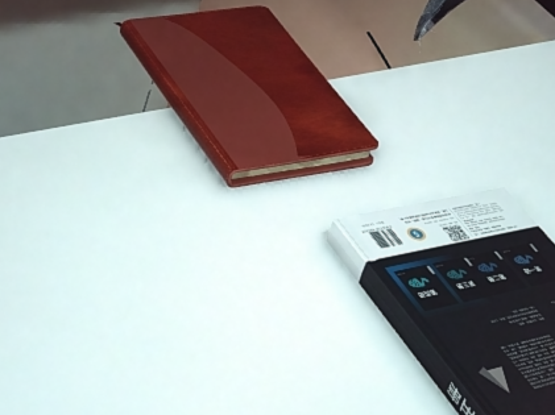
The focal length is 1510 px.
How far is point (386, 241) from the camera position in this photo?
46.67 inches

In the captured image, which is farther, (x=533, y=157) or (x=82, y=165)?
(x=533, y=157)

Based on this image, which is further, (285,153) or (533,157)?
(533,157)

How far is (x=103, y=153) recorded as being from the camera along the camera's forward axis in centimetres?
122.9

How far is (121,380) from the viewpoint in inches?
40.95

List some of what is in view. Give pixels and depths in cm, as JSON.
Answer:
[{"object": "red book", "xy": [226, 107], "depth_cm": 128.2}, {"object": "black book", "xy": [479, 264], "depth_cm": 119.1}]

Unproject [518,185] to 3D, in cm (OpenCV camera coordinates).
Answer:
(21.4, -2.0, 133.1)

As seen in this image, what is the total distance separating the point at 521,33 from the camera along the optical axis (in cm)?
307.5

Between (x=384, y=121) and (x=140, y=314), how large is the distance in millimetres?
363

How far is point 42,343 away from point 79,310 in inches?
1.76

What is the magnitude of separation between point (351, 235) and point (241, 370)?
0.167 meters

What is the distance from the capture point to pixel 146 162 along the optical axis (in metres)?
1.233

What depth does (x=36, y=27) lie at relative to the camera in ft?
5.612

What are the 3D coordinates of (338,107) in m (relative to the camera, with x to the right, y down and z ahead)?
(0.053, -0.088, 1.319)

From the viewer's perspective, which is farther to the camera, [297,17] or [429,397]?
[297,17]

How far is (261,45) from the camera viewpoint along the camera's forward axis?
53.86 inches

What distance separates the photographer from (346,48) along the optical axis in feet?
9.432

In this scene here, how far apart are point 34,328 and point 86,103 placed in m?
0.803
